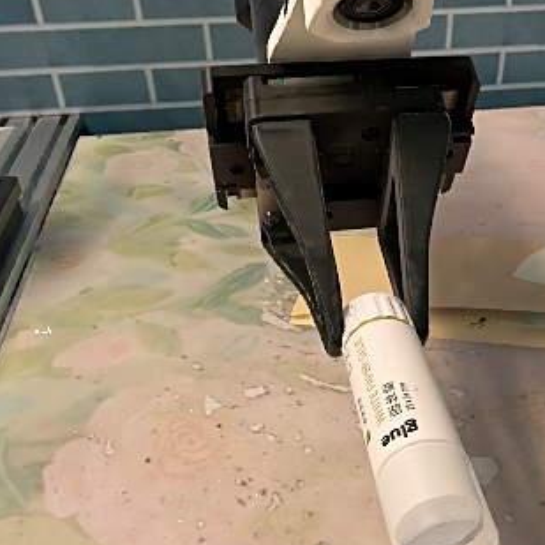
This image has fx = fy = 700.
Of the spot at pixel x=214, y=478 and the white glue stick @ x=380, y=355, the more remote from the camera is the spot at pixel x=214, y=478.
The segment joining the spot at pixel x=53, y=32 and the spot at pixel x=69, y=94 has a length of 5.9 cm.
Measured from the camera, the spot at pixel x=53, y=32 is 73.7 cm away.
The distance from the camera to the spot at pixel x=120, y=186 is 62.1 cm.
Along the camera's viewing axis, the spot at pixel x=152, y=149 is 68.8 cm out.
From the viewpoint of this photo, the spot at pixel x=69, y=94 is 76.9 cm away.
The spot at pixel x=99, y=237 has a depth from the camera of 54.5 cm.
The estimated distance from the white glue stick @ x=380, y=355 to the spot at pixel x=489, y=115 is 57.8 cm.
